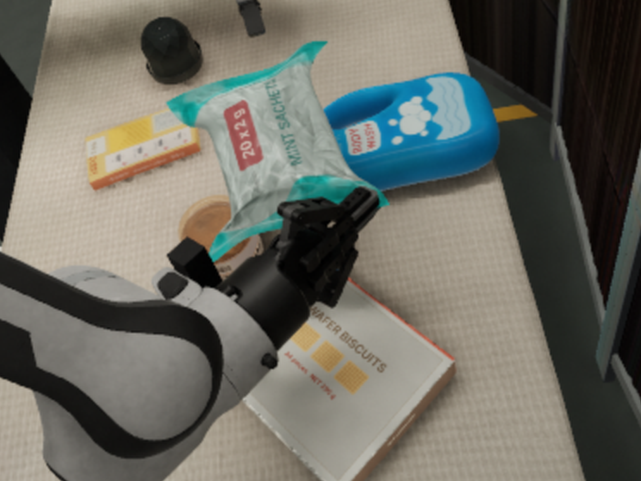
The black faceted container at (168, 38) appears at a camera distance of 102.2 cm.
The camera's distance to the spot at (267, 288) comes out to 62.2 cm.
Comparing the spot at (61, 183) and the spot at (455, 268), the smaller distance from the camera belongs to the spot at (455, 268).
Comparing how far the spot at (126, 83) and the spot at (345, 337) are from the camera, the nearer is the spot at (345, 337).
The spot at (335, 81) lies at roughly 101.7 cm from the camera.
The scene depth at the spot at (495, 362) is 76.1 cm.
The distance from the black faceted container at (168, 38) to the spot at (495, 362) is 60.3 cm.
